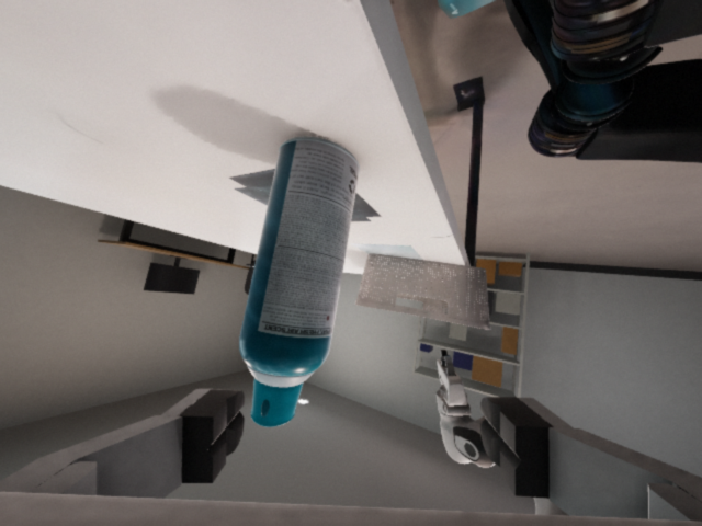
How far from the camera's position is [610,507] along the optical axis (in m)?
0.051

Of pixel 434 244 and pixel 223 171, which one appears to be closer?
pixel 223 171

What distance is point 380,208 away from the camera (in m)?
0.280

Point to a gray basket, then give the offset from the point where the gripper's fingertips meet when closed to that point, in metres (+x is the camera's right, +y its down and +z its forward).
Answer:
[461,278], offset (0.238, -0.016, 0.448)

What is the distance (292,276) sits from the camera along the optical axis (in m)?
0.153

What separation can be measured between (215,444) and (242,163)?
0.722 ft

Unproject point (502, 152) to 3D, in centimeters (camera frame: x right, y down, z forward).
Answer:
(80.2, -58.2, 128.0)

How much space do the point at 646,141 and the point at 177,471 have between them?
64.2 centimetres

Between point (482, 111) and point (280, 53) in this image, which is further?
point (482, 111)

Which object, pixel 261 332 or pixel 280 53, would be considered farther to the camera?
pixel 261 332

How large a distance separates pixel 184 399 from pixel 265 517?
5.8cm

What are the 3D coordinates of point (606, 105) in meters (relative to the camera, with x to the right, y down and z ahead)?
(0.382, -0.236, 0.363)

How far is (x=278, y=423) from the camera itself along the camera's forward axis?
15.9 cm

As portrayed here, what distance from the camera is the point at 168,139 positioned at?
0.202 meters

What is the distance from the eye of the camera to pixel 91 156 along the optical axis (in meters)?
0.262

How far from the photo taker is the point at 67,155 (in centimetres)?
27.0

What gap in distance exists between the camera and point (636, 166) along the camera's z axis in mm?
1218

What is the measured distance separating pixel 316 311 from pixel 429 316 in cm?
41.3
